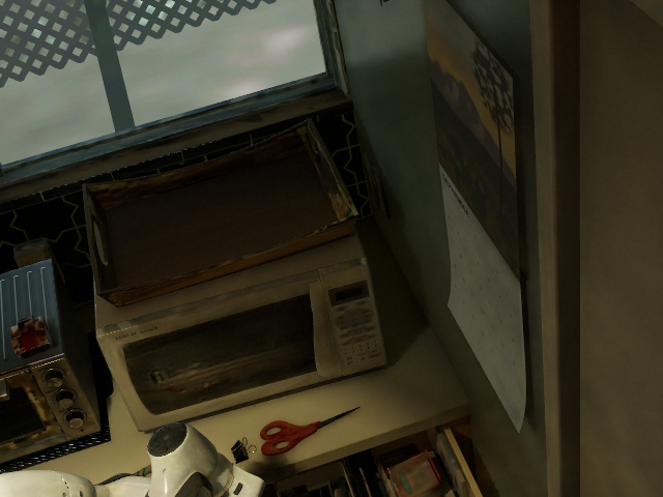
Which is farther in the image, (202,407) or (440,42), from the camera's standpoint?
(202,407)

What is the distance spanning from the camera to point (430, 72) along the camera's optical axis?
4.488 ft

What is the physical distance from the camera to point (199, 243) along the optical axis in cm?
189.9

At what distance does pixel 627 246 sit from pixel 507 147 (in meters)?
0.241

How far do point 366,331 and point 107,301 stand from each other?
49.9 centimetres

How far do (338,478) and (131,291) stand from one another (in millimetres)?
594

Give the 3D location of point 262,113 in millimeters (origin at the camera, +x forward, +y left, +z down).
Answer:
(2178, 155, -305)

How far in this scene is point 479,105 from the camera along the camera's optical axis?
1188 millimetres

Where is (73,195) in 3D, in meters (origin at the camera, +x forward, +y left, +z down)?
(2.107, 0.565, -0.117)

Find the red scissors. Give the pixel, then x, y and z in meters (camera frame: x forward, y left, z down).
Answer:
[289, 436], at (1.883, 0.082, 0.367)

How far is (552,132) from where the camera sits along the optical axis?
95.6 centimetres

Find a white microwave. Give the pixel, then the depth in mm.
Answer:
[183,373], 1847 mm

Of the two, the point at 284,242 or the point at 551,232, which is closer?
the point at 551,232

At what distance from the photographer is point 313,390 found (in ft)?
6.475

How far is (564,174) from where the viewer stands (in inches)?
39.06

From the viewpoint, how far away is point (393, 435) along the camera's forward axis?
187.8 centimetres

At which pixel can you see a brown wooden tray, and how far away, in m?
[197,230], 1.931 m

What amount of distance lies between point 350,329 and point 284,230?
0.233m

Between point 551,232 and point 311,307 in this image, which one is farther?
point 311,307

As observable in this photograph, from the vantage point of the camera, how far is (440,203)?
1.603 meters
